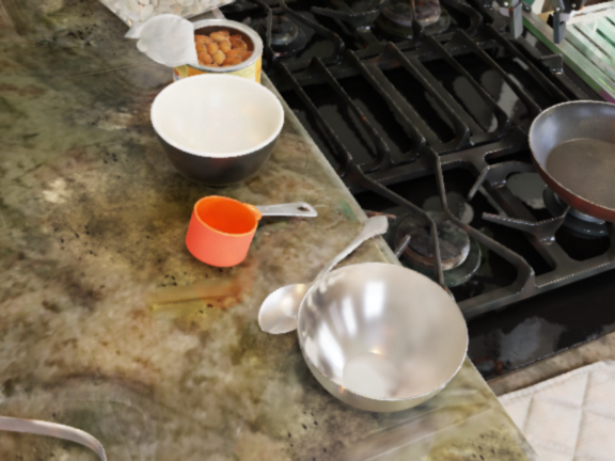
distance the silver spoon @ 283,305 and the steel mixing bowl @ 375,359
In inches, please. Format: JSON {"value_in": 3}
How far does the spot at 237,25 lie from the point of view of this shot? In inches, please. Format: JSON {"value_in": 33}
Which one is more in the foreground, the spot at 590,146 or the silver spoon @ 283,305? Format: JSON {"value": "silver spoon @ 283,305"}
does the camera sit more than 50in from the steel mixing bowl @ 375,359
Format: JSON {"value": false}
Which lies at a shorter distance from the camera: the spot at 170,251 or the grate @ 541,229? Format: JSON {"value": "spot at 170,251"}
Let me know the depth of the spot at 277,412. In inches, please. Format: JSON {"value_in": 24}
In this image, which is closer: the spot at 490,69 or the spot at 315,299? Format: JSON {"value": "spot at 315,299"}
